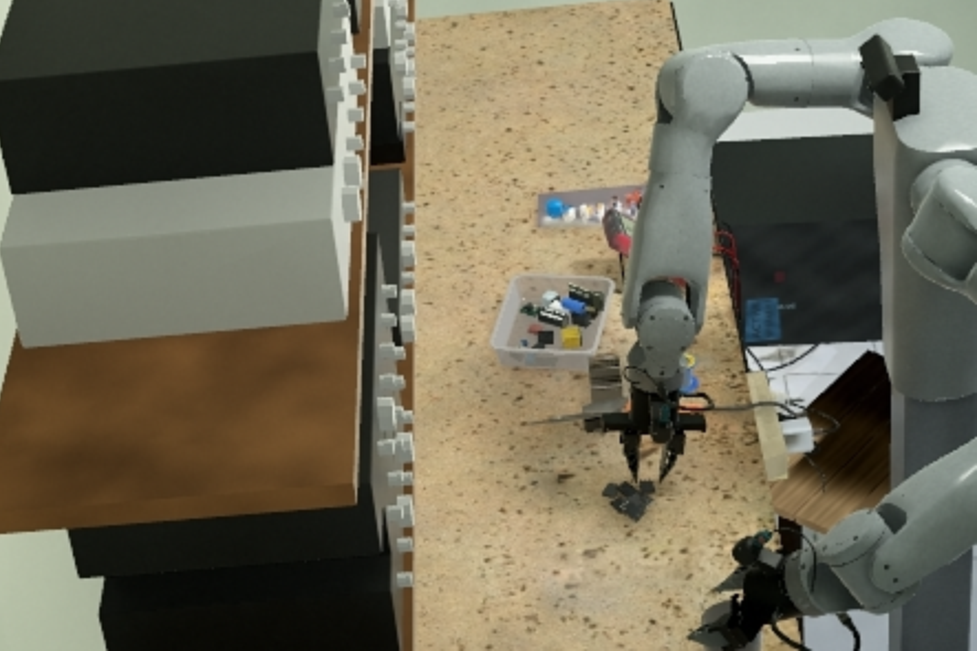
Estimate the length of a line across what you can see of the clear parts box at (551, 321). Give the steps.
Physical size ≈ 16.9 cm
Opposite edges: (496, 318), (604, 324)
Apparent size = √((604 - 496)² + (324 - 318)²) = 108 px
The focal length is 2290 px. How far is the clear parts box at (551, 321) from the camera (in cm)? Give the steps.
Distance = focal length × physical size / apparent size = 2290 × 16.9 / 108 = 358.3 cm
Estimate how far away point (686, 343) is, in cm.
302.9
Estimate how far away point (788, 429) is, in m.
3.30
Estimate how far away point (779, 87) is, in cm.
302.5
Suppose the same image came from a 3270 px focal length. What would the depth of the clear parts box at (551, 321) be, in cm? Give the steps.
Distance = focal length × physical size / apparent size = 3270 × 16.9 / 108 = 511.7 cm
